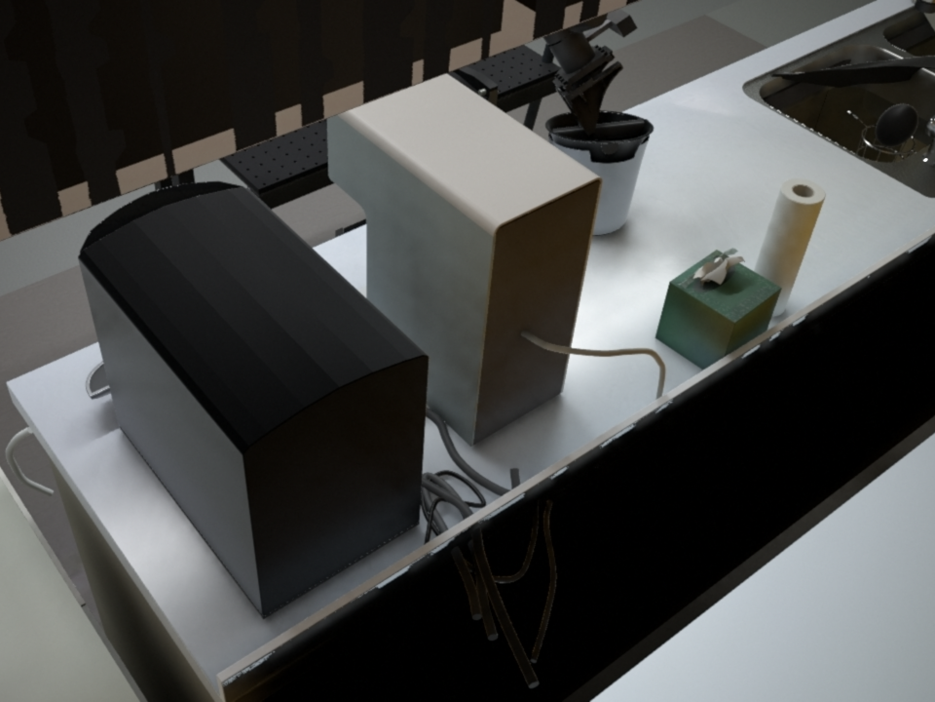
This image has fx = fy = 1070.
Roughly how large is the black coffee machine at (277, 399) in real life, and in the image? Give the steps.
Real size ≈ 52.3 cm
Edge pixels: (125, 204), (388, 542)
Apparent size = √((388 − 125)² + (542 − 204)²) = 428 px
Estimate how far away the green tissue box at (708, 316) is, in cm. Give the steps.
Real size ≈ 16.2 cm
Edge pixels: (677, 353), (749, 269)
Apparent size = √((749 − 677)² + (353 − 269)²) = 111 px
Distance from the camera = focal length × real size / apparent size = 1070 × 16.2 / 111 = 156.2 cm
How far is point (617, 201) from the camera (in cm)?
176.6
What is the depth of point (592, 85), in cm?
170.7
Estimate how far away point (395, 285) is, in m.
1.44
